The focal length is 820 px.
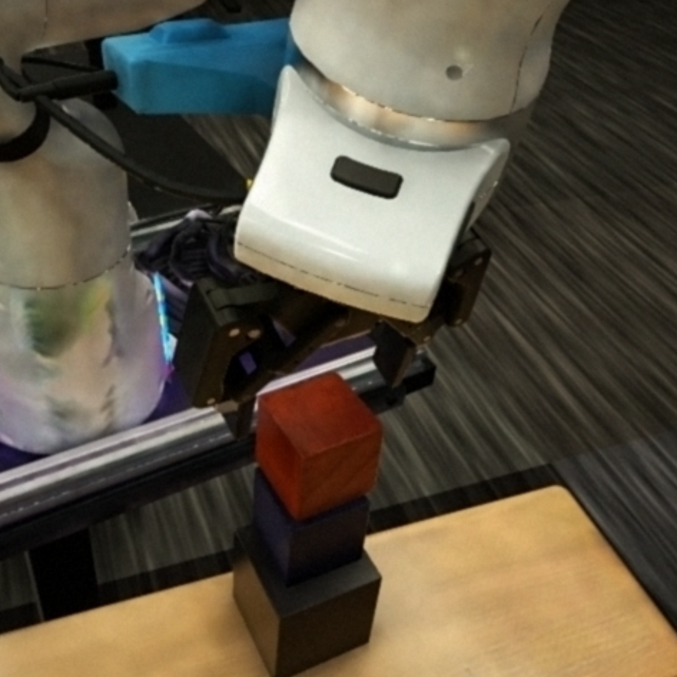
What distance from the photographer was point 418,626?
0.533 metres

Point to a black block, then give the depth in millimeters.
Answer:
[275,627], 462 millimeters

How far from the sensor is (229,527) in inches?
70.85

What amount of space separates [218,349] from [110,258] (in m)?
0.237

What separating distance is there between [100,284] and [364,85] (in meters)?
0.344

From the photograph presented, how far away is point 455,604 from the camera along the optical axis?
21.56 inches

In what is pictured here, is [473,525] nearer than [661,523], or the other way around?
[473,525]

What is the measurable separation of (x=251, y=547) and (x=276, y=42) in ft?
0.956

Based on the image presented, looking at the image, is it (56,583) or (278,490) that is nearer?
(278,490)

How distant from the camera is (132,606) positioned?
1.725ft

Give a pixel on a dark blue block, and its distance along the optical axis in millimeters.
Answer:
[321, 541], 454 millimeters

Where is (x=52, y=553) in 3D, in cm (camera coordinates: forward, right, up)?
(107.5, -37.4, -28.0)

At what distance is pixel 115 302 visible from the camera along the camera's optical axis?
560mm

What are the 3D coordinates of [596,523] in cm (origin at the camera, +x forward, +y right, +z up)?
(189.3, 58.6, -42.0)

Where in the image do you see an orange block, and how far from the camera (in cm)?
(309, 467), 41.7 cm

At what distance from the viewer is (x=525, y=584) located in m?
0.565

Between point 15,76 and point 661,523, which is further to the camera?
point 661,523

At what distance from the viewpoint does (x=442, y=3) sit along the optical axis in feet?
0.715

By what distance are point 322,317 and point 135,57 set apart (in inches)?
5.05

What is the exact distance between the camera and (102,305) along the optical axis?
1.806ft
